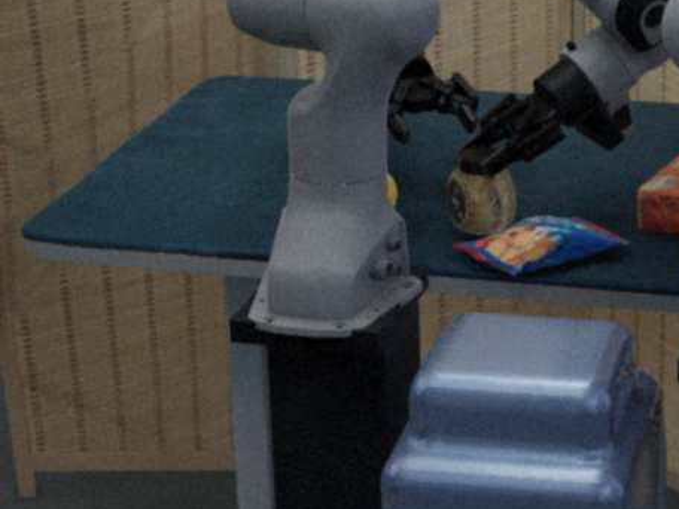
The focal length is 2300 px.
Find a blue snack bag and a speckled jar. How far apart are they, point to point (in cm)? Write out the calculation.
Blue snack bag: pixel (584, 237), depth ≈ 272.6 cm
Speckled jar: pixel (477, 198), depth ≈ 278.2 cm
Difference in the image plane ≈ 13.5 cm
Depth difference = 278.2 − 272.6 = 5.6 cm
Distance = √(difference in the image plane² + depth difference²) = √(13.5² + 5.6²) = 14.6 cm
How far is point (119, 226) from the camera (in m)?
2.880
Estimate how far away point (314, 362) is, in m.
2.602
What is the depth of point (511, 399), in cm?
234.5
